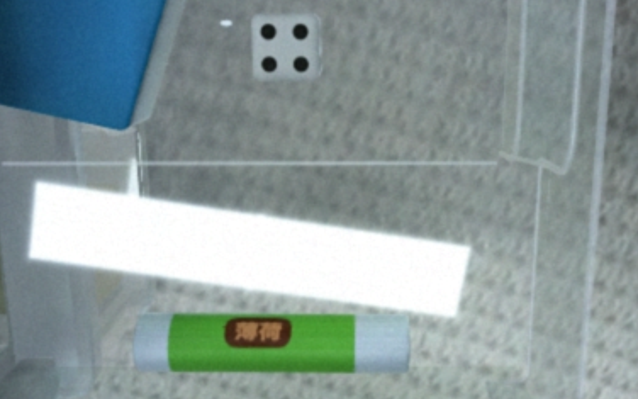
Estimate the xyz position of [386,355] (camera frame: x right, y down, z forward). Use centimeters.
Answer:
(1.7, 4.0, 19.0)

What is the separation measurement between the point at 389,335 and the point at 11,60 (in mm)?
112

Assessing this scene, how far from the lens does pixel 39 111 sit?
173 mm

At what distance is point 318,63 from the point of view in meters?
0.174

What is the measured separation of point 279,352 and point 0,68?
0.310 ft

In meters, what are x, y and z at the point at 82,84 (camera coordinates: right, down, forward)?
(-0.054, -0.026, 0.171)

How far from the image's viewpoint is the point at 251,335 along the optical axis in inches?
7.56

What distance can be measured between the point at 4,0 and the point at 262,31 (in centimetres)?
5.7

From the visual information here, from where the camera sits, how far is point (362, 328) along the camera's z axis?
192 millimetres

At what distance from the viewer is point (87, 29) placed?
0.551 feet

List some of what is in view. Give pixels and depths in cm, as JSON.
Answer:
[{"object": "blue block", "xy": [119, 0], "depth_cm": 16.6}, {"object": "white die", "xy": [292, 34], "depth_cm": 17.2}, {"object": "green cylinder", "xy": [275, 338], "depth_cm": 19.1}]

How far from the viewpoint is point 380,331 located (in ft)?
0.626

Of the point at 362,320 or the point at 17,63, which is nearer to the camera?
the point at 17,63

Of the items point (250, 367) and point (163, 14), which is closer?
point (163, 14)

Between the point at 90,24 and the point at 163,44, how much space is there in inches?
0.71

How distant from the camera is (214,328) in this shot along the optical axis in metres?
0.193

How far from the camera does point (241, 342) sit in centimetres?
19.2
